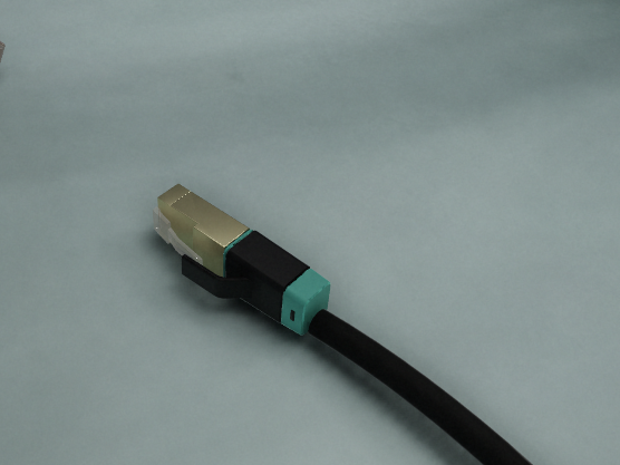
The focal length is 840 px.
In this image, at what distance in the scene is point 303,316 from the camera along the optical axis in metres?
0.166

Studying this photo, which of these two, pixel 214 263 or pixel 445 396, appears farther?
pixel 214 263

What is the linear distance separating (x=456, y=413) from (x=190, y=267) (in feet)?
0.199

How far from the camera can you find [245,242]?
173mm

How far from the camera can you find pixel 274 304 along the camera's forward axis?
17.0cm

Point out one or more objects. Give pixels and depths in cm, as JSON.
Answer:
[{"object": "long black cable", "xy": [506, 457], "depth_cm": 14.7}]

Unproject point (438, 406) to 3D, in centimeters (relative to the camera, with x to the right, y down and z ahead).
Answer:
(2.4, 3.2, 15.4)

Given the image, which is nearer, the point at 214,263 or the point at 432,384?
the point at 432,384

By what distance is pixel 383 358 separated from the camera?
16.1 centimetres

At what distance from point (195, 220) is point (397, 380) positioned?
54mm

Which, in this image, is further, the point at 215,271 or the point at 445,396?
the point at 215,271

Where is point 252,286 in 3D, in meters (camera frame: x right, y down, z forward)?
(-0.012, 0.011, 0.171)

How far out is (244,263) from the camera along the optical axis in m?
0.170

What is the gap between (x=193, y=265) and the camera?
6.78 inches

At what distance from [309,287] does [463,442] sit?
0.041m

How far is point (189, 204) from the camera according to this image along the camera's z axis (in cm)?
18.0

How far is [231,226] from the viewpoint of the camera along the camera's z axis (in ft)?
0.578
